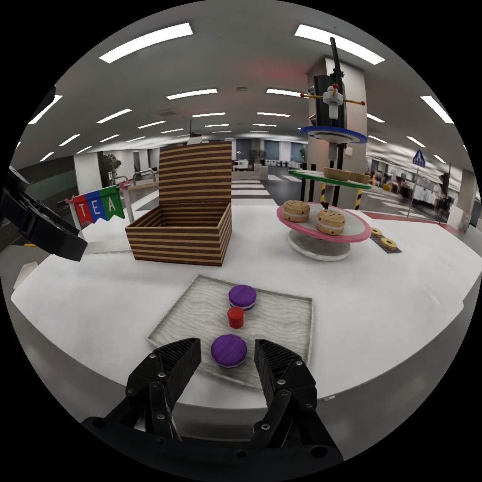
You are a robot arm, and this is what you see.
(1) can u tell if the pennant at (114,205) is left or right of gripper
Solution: Left.
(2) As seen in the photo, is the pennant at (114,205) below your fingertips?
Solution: No.
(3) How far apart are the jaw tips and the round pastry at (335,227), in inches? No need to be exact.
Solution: Roughly 9 inches.
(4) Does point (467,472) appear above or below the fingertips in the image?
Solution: Below.
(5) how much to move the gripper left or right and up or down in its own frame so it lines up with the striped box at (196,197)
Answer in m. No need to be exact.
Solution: 0.10 meters to the left; 0.24 meters up.
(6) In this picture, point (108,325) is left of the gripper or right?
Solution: Left.
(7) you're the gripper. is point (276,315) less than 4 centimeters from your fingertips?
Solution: No.
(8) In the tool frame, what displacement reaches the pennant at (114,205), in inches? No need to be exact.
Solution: 11 inches to the left; 8 inches up; 6 inches forward.
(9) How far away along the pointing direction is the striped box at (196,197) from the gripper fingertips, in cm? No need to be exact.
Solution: Roughly 23 centimeters.
